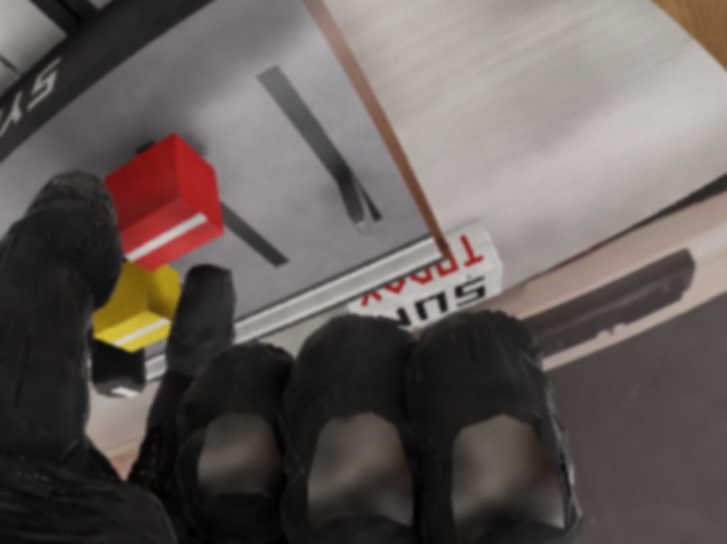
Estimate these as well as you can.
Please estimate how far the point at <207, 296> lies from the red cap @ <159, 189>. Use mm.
The real-world distance between the point at <207, 296> and the red cap @ <159, 189> is approximately 31 mm.
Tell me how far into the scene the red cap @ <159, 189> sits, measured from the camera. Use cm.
The range from the camera to the red cap @ <159, 189> is 10.2 cm.
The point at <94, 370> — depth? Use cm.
The estimated depth of the point at <94, 370> from the camera is 17.1 cm.
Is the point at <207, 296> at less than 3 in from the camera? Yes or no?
No
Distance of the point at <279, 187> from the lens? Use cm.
The distance from the camera to the point at <279, 187> is 14.5 cm.
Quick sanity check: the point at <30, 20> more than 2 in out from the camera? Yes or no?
Yes
